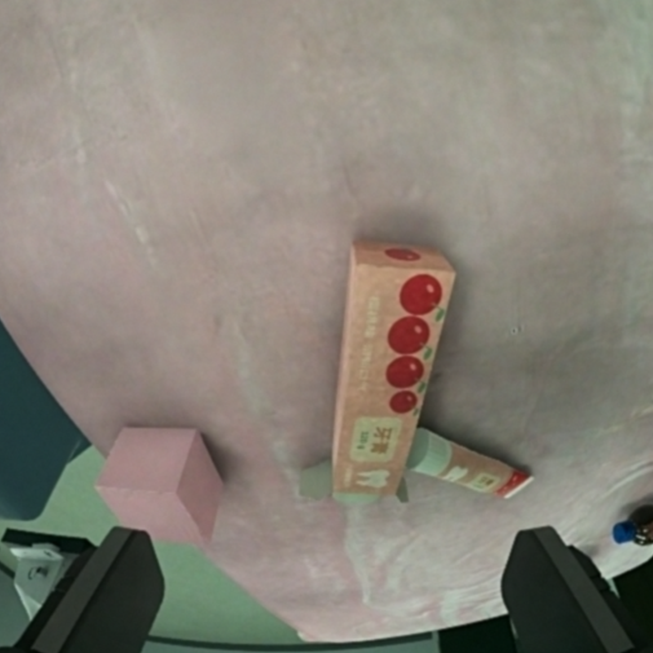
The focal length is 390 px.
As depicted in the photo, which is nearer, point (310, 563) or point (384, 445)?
point (384, 445)

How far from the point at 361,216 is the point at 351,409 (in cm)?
10.6

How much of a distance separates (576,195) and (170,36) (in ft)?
0.762

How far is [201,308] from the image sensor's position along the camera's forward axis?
0.227m

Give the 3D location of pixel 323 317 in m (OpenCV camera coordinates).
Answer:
(-0.002, -0.005, 0.230)

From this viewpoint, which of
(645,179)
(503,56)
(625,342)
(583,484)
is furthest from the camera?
(583,484)

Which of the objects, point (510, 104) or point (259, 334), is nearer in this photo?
point (510, 104)

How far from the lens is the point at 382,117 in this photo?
0.565 ft

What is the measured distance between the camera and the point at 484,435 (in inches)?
11.13

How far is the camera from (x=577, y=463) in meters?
0.308

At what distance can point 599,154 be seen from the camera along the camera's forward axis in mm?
172

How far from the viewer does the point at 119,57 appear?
0.494ft

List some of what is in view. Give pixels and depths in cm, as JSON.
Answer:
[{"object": "toothpaste box", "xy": [393, 388], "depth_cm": 21.1}, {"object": "pink cube block", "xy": [168, 473], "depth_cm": 24.1}]

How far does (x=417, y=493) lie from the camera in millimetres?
321

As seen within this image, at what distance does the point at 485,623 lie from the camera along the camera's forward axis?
1136mm

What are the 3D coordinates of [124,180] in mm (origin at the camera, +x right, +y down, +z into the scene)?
(-110, -81, 186)

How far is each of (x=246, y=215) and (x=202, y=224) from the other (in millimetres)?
25

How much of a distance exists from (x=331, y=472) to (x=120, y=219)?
224 mm
